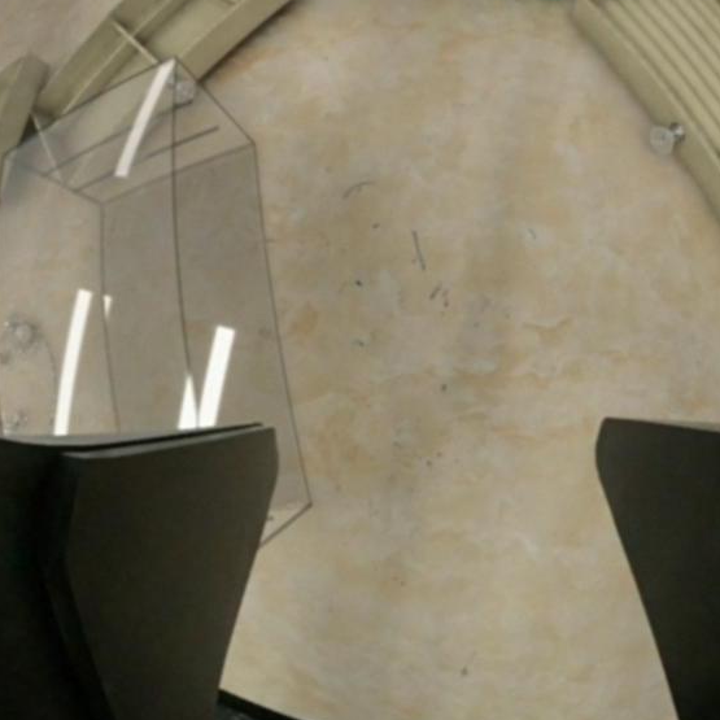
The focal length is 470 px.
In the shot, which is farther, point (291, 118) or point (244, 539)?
point (291, 118)

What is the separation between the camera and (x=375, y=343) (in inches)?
10.39

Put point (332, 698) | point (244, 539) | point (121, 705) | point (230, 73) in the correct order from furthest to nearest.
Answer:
point (230, 73), point (332, 698), point (244, 539), point (121, 705)

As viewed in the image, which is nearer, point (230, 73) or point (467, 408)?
point (467, 408)

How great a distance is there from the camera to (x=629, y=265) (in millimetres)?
234

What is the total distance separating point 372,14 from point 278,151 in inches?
4.99

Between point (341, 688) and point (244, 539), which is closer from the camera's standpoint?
point (244, 539)

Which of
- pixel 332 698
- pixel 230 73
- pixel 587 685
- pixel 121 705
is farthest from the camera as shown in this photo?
pixel 230 73

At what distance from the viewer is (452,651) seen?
9.77 inches

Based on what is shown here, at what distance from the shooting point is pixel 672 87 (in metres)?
0.21

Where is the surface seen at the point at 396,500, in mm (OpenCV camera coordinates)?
(20, 80, 259)

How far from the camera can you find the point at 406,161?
0.26 meters

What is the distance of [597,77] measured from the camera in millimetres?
239

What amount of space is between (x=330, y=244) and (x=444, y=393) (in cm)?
10.9

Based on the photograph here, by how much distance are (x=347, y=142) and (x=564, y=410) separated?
0.21 meters

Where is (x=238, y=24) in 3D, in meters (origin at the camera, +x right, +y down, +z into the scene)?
(-0.094, -0.236, 0.267)

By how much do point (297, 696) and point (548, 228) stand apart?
13.63 inches

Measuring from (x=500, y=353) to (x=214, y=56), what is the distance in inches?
11.31

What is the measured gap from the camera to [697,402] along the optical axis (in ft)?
0.73

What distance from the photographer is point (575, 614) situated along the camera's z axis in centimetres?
23.3

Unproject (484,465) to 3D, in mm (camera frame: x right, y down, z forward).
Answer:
(68, 59, 249)

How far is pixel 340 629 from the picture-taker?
263 mm
